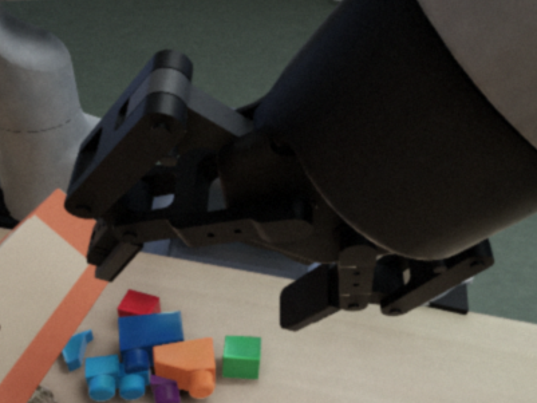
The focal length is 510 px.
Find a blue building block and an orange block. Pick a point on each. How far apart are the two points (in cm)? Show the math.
Blue building block: at (134, 331), depth ~ 54.2 cm
Orange block: at (181, 356), depth ~ 52.2 cm
Gap in the image plane ~ 5.7 cm
Depth gap = 54.2 - 52.2 = 2.0 cm
Total distance = sqrt(gap in the image plane**2 + depth gap**2) = sqrt(5.7**2 + 2.0**2) = 6.0 cm
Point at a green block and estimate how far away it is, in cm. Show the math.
Pixel: (237, 355)
Edges: (240, 378), (242, 336)
Size in pixels = sqrt((242 - 240)**2 + (378 - 336)**2) = 42 px
Real size ~ 4.7 cm
Depth = focal length * real size / size in pixels = 510 * 4.7 / 42 = 57.1 cm
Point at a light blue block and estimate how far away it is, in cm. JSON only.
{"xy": [78, 347], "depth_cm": 54.9}
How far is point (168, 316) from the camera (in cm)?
55.9
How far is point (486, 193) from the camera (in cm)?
11.0
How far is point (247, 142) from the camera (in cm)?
14.2
